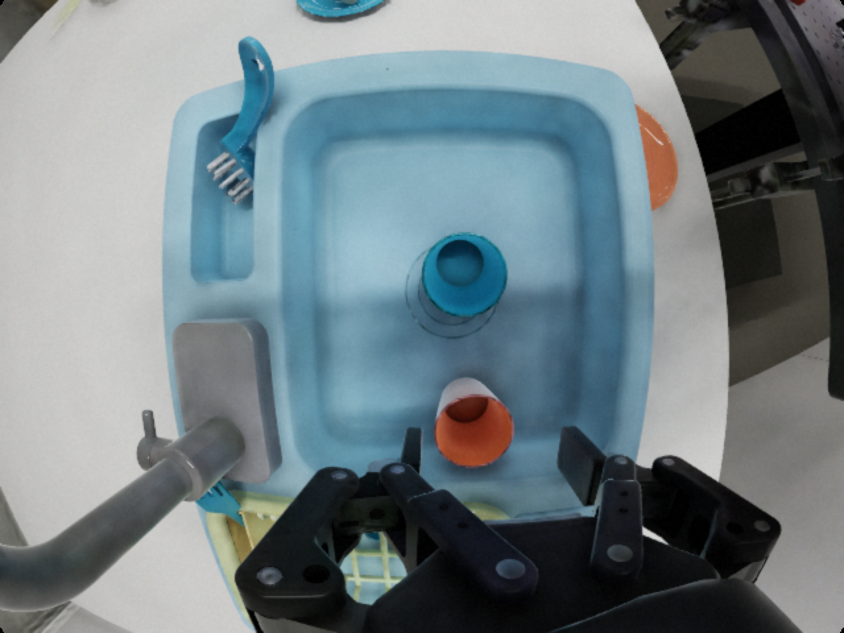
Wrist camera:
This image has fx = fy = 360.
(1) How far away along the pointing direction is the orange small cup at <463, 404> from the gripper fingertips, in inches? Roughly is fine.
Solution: Around 2 in
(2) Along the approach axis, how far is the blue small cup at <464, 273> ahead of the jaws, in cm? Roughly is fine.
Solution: Around 6 cm
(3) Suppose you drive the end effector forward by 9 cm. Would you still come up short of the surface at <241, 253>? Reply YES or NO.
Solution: NO
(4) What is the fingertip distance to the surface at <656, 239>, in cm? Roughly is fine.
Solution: Around 22 cm
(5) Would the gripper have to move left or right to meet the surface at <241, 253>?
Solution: Left
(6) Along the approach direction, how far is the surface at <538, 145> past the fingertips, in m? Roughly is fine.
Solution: Around 0.06 m
